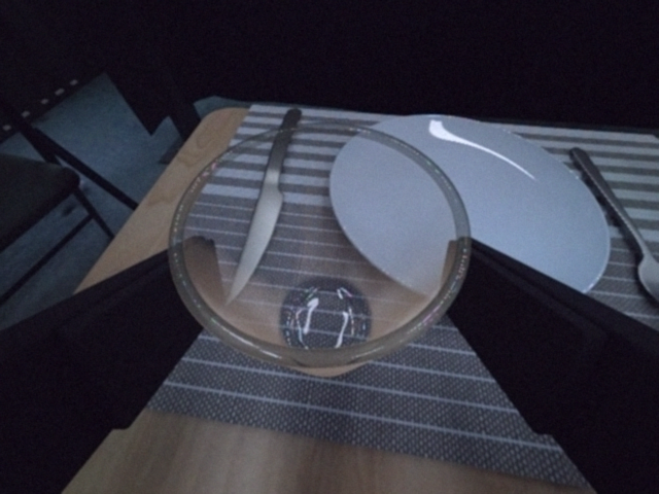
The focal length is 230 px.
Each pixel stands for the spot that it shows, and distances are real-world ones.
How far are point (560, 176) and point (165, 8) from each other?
131.0 cm

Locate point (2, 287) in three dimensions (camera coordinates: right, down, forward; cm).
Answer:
(-112.9, 14.0, 79.4)

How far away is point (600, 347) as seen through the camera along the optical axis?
3.3cm

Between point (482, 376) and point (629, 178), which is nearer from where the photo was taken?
point (482, 376)

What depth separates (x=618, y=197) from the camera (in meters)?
0.203

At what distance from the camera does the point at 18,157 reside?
48.6 centimetres

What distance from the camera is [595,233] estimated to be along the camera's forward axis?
0.160 metres

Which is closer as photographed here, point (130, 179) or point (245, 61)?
point (245, 61)

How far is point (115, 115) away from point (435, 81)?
1743mm

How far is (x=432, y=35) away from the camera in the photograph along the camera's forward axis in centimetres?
79.1

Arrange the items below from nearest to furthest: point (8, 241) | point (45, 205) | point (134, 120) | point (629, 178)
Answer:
1. point (629, 178)
2. point (8, 241)
3. point (45, 205)
4. point (134, 120)

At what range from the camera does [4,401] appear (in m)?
0.028

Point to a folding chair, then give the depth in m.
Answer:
(23, 180), 0.450 m

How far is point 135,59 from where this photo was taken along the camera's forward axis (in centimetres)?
84.2

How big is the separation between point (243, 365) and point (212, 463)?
1.70 inches

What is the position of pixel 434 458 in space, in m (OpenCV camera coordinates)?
(0.051, 0.103, 0.112)

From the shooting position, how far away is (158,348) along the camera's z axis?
4.8cm

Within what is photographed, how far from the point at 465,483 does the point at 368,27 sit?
1.115 m
